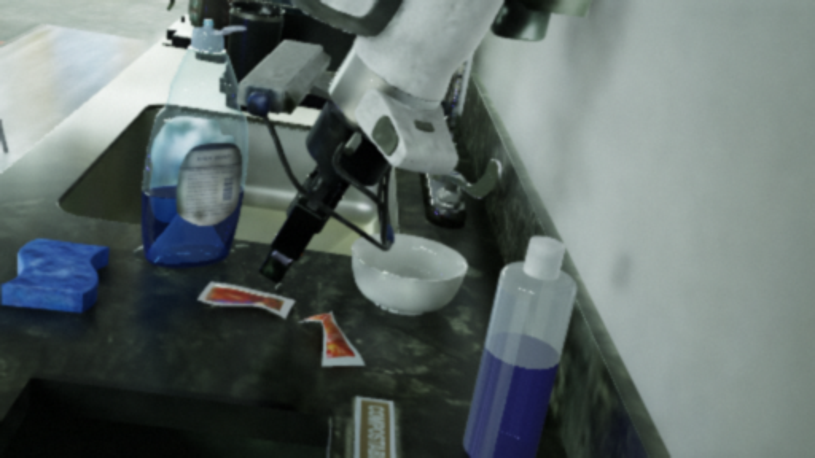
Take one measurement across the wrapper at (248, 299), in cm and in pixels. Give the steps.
Actual span ≈ 8.5 cm
Edges: (203, 291), (291, 307)
Span in pixels = √((291 - 203)² + (307 - 291)²) = 89 px
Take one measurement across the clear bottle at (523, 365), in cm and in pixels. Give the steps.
Actual span ≈ 5.7 cm
Edges: (480, 356), (557, 373)
Span in pixels = √((557 - 480)² + (373 - 356)²) = 79 px
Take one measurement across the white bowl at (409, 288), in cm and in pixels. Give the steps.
Actual span ≈ 10.9 cm
Edges: (353, 274), (464, 274)
Span in pixels = 464 - 353 = 111 px
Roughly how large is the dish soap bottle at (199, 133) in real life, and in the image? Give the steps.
Actual span ≈ 21.6 cm
Edges: (183, 268), (210, 52)
Span in pixels = √((210 - 183)² + (268 - 52)²) = 218 px
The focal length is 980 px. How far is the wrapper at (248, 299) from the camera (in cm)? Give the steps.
Distance from the camera = focal length · actual span / span in pixels = 980 · 8.5 / 89 = 93.6 cm
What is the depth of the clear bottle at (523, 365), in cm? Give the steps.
Distance from the camera = focal length · actual span / span in pixels = 980 · 5.7 / 79 = 70.7 cm
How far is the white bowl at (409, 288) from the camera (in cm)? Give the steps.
Distance from the camera = focal length · actual span / span in pixels = 980 · 10.9 / 111 = 96.2 cm
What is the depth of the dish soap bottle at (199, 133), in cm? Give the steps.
Distance from the camera = focal length · actual span / span in pixels = 980 · 21.6 / 218 = 97.1 cm
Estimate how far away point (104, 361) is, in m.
0.792
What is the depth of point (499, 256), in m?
1.170
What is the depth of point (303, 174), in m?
1.611
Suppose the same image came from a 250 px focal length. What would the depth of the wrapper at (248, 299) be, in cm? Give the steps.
Distance from the camera = focal length · actual span / span in pixels = 250 · 8.5 / 89 = 23.9 cm
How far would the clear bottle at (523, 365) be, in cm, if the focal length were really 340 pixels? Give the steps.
Distance from the camera = focal length · actual span / span in pixels = 340 · 5.7 / 79 = 24.5 cm
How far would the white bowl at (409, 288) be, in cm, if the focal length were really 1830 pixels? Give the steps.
Distance from the camera = focal length · actual span / span in pixels = 1830 · 10.9 / 111 = 179.7 cm
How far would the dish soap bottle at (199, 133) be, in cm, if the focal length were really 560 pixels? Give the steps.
Distance from the camera = focal length · actual span / span in pixels = 560 · 21.6 / 218 = 55.5 cm
